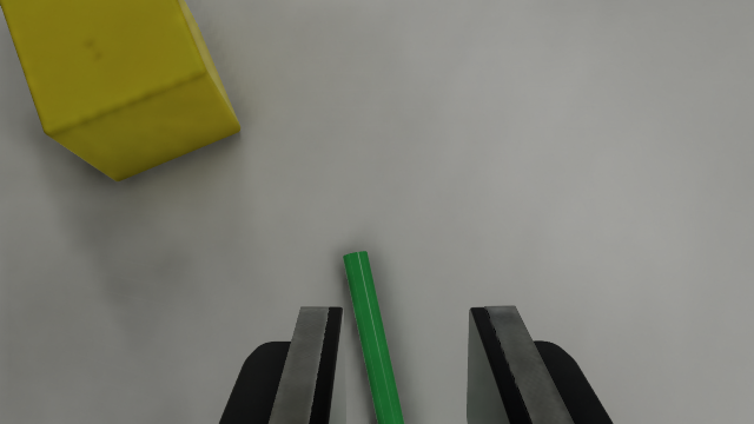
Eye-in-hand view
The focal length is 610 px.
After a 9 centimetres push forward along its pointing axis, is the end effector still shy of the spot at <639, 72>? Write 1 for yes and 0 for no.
1
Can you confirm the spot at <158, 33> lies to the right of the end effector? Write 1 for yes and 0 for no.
0
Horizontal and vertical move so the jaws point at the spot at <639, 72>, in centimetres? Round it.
Right by 10 centimetres / up by 4 centimetres
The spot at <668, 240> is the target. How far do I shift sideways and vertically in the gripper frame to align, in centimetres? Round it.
Right by 10 centimetres / down by 2 centimetres
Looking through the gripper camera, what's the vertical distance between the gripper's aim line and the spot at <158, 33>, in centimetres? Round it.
Up by 5 centimetres
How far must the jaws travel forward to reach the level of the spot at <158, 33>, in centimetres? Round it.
10 centimetres
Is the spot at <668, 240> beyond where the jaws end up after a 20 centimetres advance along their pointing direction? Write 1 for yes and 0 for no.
0
